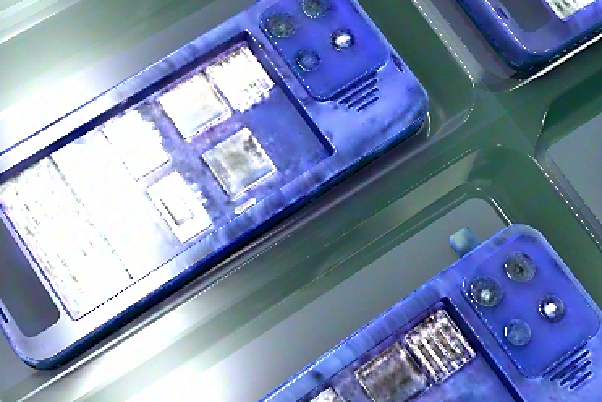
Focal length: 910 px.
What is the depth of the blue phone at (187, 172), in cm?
24.6
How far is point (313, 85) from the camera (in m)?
0.25
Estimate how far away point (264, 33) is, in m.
0.25
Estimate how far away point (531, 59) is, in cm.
26.0
